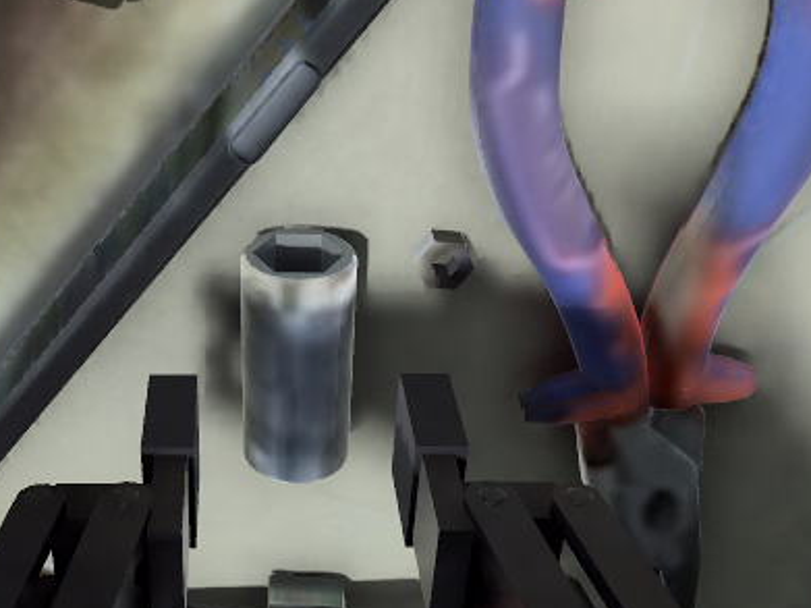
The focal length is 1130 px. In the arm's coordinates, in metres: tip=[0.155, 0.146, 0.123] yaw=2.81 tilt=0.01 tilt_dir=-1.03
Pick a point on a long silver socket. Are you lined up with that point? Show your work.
Long silver socket: pixel (301, 436)
Going straight down, the gripper lands at: (288, 303)
Error right in the picture ~ 0.003 m
Error up in the picture ~ -0.028 m
Picture right, in the arm's axes = (cos(yaw), sin(yaw)) = (cos(2.81), sin(2.81)) = (-0.946, 0.326)
Picture up, in the arm's axes = (-sin(yaw), cos(yaw)) = (-0.326, -0.946)
Move = error right * picture right + error up * picture up = 0.003 * (-0.946, 0.326) + (-0.028) * (-0.326, -0.946) = (0.006, 0.027) m
Target = tip + move = (0.155, 0.146) + (0.006, 0.027) = (0.161, 0.173) m
Distance to move = sqrt(0.006**2 + 0.027**2) = 0.028 m
Lined up (within 0.02 m)? 0.028 >= 0.02, so no
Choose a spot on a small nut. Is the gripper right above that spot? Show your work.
Small nut: pixel (463, 260)
Going straight down, the gripper lands at: (288, 303)
Error right in the picture ~ 0.033 m
Error up in the picture ~ 0.000 m
Picture right, in the arm's axes = (cos(yaw), sin(yaw)) = (cos(2.81), sin(2.81)) = (-0.946, 0.326)
Picture up, in the arm's axes = (-sin(yaw), cos(yaw)) = (-0.326, -0.946)
Move = error right * picture right + error up * picture up = 0.033 * (-0.946, 0.326) + 0.000 * (-0.326, -0.946) = (-0.031, 0.011) m
Target = tip + move = (0.155, 0.146) + (-0.031, 0.011) = (0.124, 0.157) m
Distance to move = sqrt((-0.031)**2 + 0.011**2) = 0.033 m
Lined up (within 0.02 m)? 0.033 >= 0.02, so no
